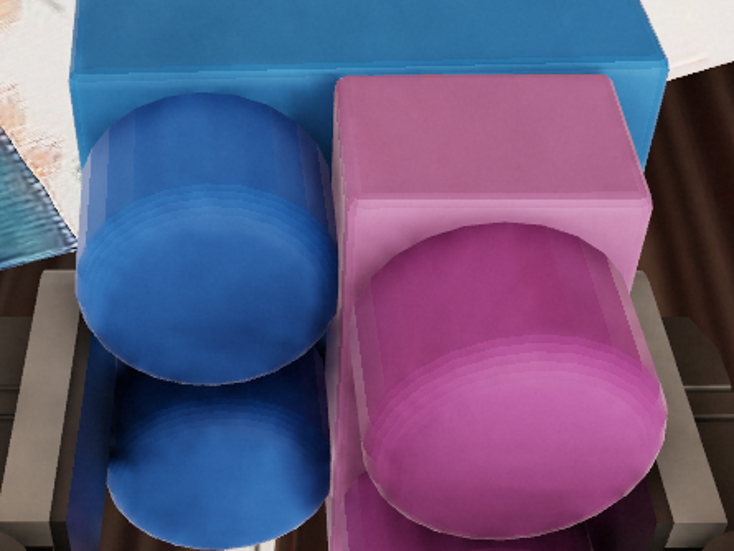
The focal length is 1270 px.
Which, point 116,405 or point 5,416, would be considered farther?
point 116,405

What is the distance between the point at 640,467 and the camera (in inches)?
4.72

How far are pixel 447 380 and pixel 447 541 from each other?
0.096 feet

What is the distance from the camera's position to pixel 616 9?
0.144m

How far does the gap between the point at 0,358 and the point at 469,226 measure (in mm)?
54

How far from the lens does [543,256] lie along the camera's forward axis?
0.118 m

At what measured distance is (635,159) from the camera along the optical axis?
0.411ft

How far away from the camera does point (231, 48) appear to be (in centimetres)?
13.6

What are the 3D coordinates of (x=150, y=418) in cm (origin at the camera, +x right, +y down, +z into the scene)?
(-2.5, 1.7, 14.6)

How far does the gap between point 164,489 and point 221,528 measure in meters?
0.011

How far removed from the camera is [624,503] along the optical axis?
0.132 meters

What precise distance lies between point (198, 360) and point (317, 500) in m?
0.030

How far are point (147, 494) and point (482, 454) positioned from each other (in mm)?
51

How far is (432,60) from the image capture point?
136 millimetres

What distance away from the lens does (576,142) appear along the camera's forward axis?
0.415ft

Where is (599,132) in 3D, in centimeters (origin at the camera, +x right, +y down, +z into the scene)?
(2.3, -1.4, 12.8)

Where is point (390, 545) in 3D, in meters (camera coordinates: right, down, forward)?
(0.002, 0.029, 0.137)

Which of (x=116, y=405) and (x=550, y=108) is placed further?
(x=116, y=405)

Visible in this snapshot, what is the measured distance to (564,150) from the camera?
12.5cm

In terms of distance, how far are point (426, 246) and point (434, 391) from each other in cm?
1.6
